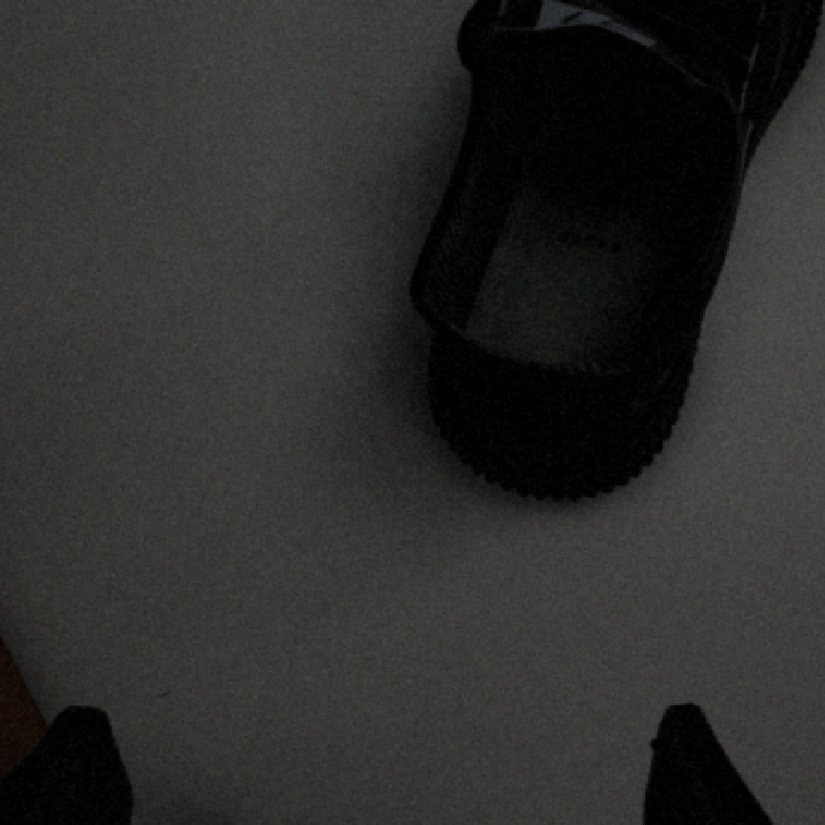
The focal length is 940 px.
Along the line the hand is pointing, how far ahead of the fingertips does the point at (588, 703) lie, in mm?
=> About 125 mm, forward only.
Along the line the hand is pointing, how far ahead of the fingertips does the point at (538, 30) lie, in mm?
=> About 154 mm, forward only.
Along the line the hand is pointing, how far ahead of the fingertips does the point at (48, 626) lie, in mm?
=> About 158 mm, forward only.
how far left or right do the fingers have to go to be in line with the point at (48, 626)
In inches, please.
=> Estimate: 5.3 in left.
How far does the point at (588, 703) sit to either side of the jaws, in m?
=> About 0.053 m right, I think.
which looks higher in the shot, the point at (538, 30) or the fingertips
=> In the shot, the point at (538, 30) appears higher than the fingertips.
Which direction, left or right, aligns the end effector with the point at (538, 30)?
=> right
